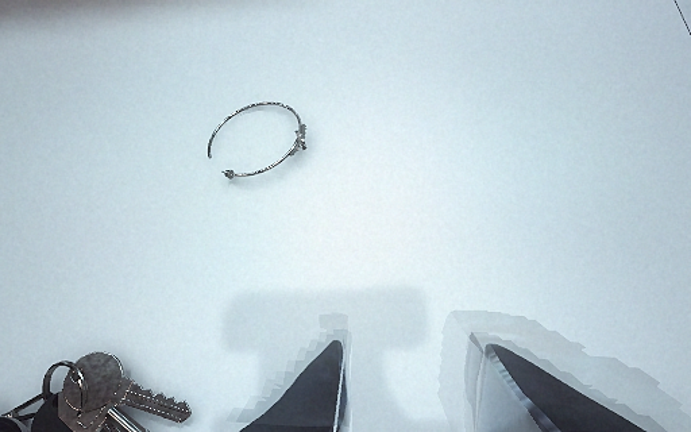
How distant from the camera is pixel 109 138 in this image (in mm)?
286

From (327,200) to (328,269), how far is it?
3.7 centimetres

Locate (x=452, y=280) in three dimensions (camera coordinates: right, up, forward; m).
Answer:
(0.046, -0.028, 0.212)

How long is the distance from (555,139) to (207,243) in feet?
0.583

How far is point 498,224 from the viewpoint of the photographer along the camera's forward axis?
0.222 m

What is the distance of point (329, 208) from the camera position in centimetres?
24.0

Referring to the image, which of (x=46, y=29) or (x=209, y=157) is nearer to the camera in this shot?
(x=209, y=157)

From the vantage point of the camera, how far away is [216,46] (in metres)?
0.316

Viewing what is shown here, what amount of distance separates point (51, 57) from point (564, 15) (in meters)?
0.330

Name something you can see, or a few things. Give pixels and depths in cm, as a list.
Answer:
- silver hoop [300, 138]: 25.3 cm

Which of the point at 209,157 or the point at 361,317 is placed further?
the point at 209,157

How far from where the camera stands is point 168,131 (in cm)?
28.2

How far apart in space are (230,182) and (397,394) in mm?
135

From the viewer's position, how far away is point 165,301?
22.6 cm

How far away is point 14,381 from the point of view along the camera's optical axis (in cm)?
21.6

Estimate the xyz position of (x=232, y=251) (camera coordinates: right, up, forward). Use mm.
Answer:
(-54, -17, 235)

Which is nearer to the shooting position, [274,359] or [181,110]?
[274,359]

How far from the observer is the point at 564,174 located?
23.1cm
